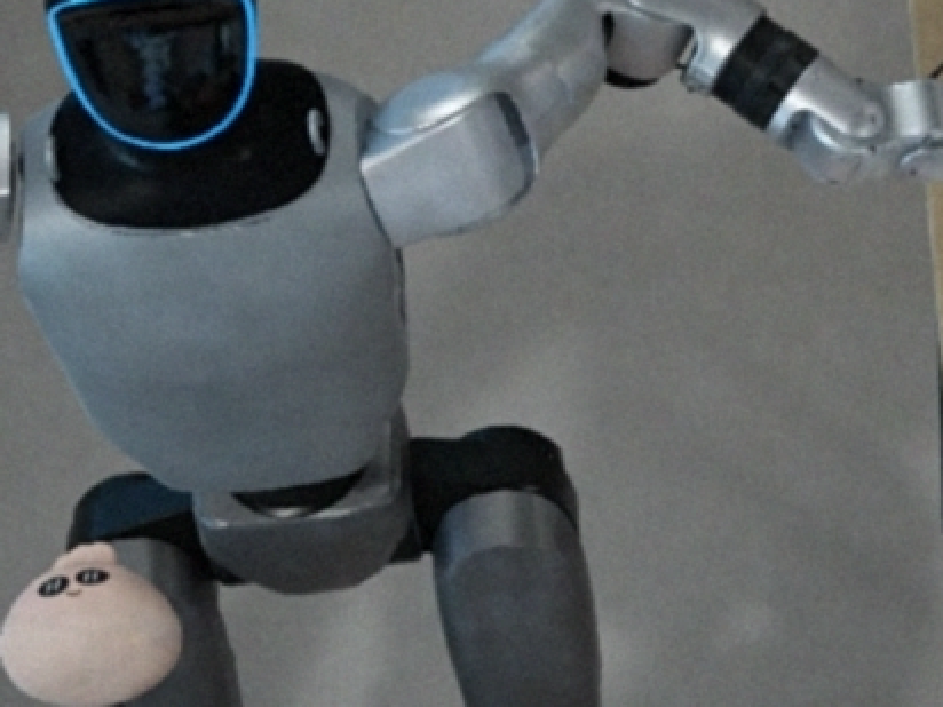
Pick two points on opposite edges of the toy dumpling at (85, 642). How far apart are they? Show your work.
Physical size ≈ 8.7 cm
Opposite edges: (32, 696), (147, 581)
Size in pixels = √((147 − 32)² + (696 − 581)²) = 163 px
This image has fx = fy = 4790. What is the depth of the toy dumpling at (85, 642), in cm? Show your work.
Distance from the camera = focal length × physical size / size in pixels = 4790 × 8.7 / 163 = 255.7 cm
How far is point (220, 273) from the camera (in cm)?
262.8
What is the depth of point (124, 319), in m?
2.645
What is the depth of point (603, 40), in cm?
274.1
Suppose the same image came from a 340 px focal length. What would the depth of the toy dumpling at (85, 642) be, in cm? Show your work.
Distance from the camera = focal length × physical size / size in pixels = 340 × 8.7 / 163 = 18.1 cm
